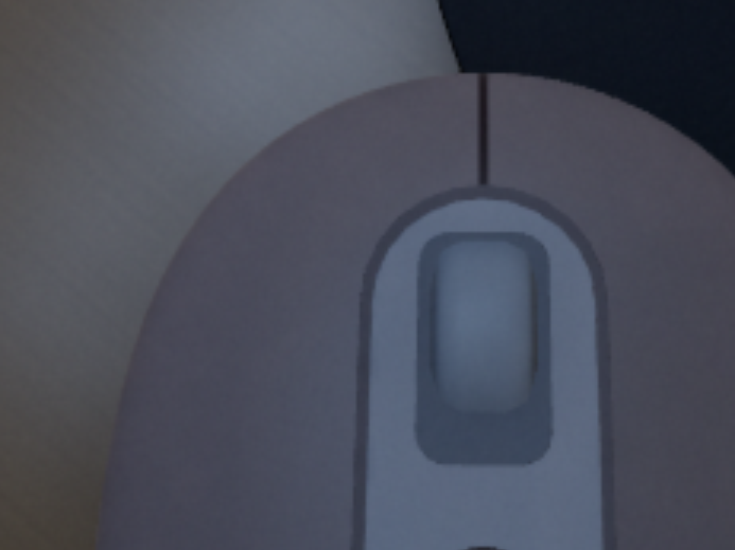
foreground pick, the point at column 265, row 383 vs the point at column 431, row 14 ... The point at column 265, row 383
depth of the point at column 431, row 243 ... 98 millimetres
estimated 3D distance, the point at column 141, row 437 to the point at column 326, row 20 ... 85 millimetres
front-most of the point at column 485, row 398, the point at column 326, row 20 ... The point at column 485, row 398
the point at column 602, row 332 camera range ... 95 millimetres
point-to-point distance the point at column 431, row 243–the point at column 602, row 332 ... 14 millimetres
